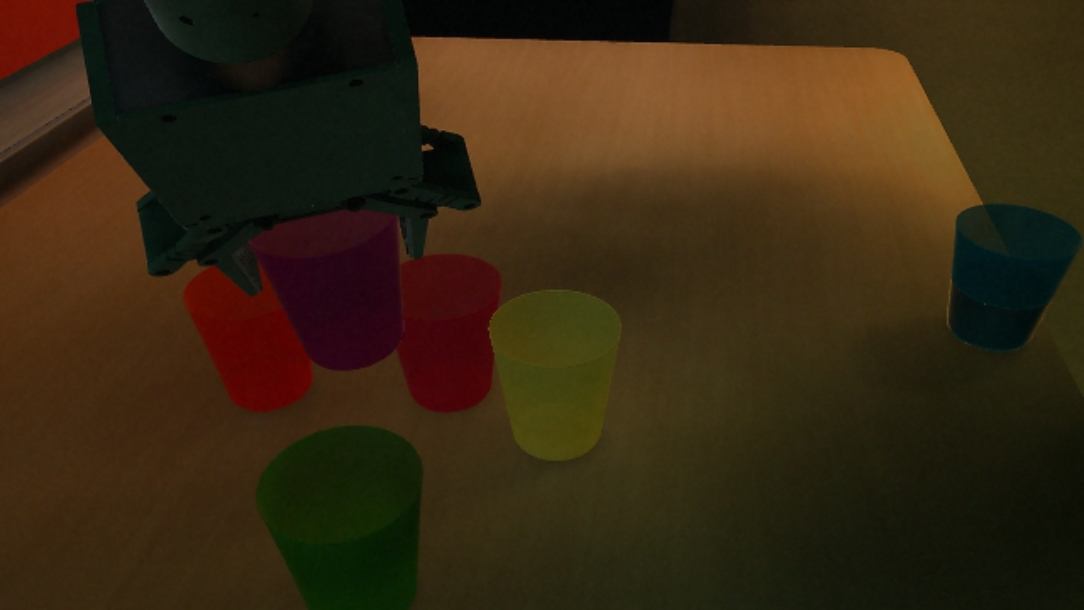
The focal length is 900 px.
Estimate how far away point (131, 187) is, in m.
0.883
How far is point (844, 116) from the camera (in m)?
0.989
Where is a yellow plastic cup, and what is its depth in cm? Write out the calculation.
Pixel: (558, 422)
Edges: (530, 453), (562, 289)
Span in the image = sqrt((562 - 530)**2 + (453 - 289)**2) = 167 px
Actual span ~ 10.2 cm
Distance = focal length * actual span / span in the image = 900 * 10.2 / 167 = 55.0 cm
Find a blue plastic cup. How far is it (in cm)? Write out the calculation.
Pixel: (991, 290)
Edges: (1007, 352), (1021, 206)
Span in the image = sqrt((1021 - 1007)**2 + (352 - 206)**2) = 147 px
Actual span ~ 10.3 cm
Distance = focal length * actual span / span in the image = 900 * 10.3 / 147 = 63.1 cm
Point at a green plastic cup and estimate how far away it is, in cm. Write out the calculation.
Pixel: (342, 482)
Edges: (262, 517), (419, 517)
Span in the image = 419 - 262 = 157 px
Actual span ~ 7.6 cm
Distance = focal length * actual span / span in the image = 900 * 7.6 / 157 = 43.6 cm
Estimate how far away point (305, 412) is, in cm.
59.4
